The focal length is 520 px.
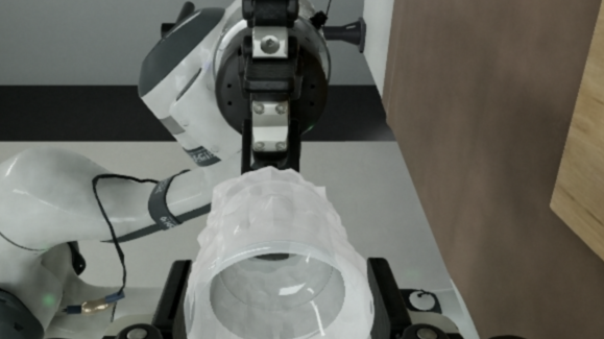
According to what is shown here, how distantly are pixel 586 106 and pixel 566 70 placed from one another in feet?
0.197

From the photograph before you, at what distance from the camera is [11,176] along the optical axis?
0.521 m

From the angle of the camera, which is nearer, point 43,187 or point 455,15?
point 43,187

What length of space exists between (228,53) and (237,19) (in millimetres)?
53

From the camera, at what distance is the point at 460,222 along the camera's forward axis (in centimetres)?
60.0

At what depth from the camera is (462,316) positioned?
0.705 meters

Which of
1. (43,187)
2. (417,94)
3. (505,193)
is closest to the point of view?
(505,193)

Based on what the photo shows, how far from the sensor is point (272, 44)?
243mm

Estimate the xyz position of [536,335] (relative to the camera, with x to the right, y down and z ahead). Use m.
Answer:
(0.189, 0.134, 0.428)

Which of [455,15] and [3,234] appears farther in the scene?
[455,15]

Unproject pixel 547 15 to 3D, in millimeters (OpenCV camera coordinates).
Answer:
(189, -120, 416)

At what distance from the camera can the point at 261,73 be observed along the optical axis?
0.734 feet

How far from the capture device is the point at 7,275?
1.918 feet

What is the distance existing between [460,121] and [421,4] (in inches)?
9.43

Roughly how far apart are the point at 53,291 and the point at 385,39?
724 mm

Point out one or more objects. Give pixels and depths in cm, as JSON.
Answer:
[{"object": "clear glass", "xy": [269, 272], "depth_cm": 16.7}]

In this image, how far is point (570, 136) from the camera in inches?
14.06

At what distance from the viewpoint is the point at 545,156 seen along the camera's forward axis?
16.44 inches
